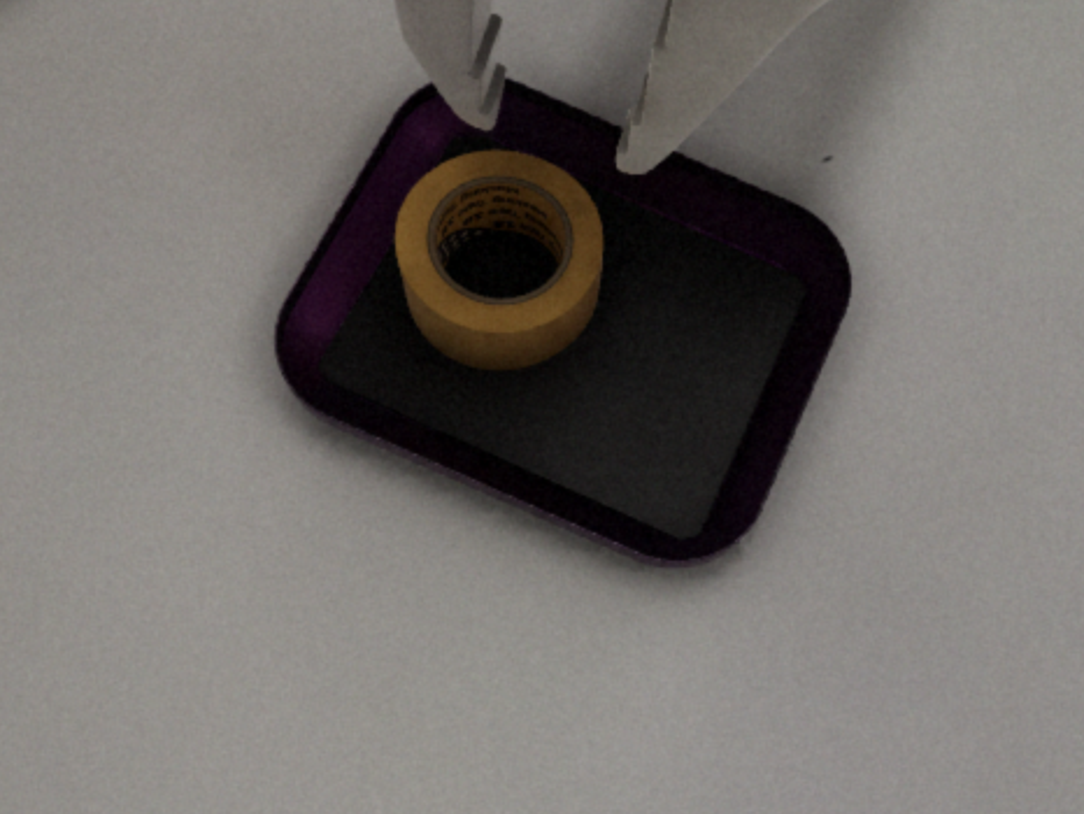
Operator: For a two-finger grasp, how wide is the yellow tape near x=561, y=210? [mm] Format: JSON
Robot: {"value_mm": 41}
